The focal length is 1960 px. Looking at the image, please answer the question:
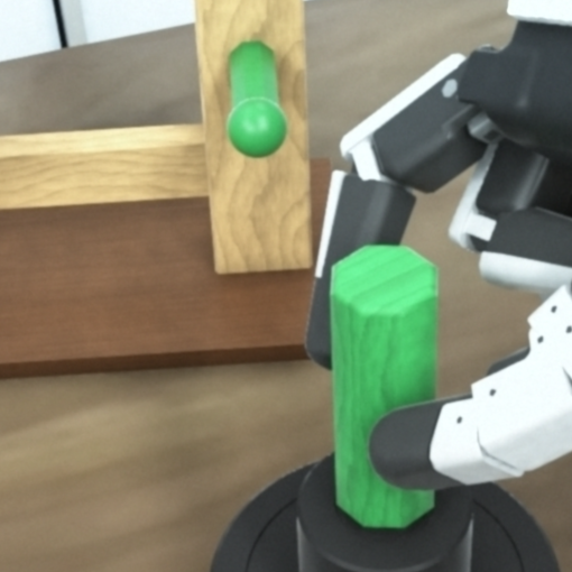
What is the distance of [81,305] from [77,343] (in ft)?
0.057

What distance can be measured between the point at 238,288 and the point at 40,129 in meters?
0.121

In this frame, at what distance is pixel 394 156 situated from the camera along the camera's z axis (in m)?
0.467

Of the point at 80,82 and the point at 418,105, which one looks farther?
the point at 80,82

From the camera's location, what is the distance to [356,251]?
469 mm

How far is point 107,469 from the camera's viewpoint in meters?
0.597

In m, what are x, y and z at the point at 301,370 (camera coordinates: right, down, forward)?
(0.005, 0.027, 0.624)

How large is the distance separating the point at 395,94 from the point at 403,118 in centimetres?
25.7

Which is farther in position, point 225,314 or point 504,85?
point 225,314

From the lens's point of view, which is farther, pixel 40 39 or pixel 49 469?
pixel 40 39

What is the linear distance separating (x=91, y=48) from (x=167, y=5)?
36mm

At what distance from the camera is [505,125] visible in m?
0.448

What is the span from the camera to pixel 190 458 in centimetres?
60.0

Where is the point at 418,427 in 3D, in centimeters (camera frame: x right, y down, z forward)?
(3.0, 3.2, 43.5)

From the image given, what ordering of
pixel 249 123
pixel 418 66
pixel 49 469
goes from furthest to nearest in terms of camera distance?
pixel 418 66 → pixel 49 469 → pixel 249 123

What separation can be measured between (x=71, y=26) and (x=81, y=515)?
0.789ft

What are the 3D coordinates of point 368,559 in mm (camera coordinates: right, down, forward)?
(20, 67, 478)

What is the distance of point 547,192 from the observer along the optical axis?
46.7 centimetres

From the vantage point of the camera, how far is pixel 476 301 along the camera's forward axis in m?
0.644

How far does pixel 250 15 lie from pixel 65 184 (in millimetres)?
88

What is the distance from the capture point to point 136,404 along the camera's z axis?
0.616 meters

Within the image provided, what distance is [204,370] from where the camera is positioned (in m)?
0.626

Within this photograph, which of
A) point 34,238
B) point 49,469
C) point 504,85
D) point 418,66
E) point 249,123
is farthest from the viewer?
point 418,66
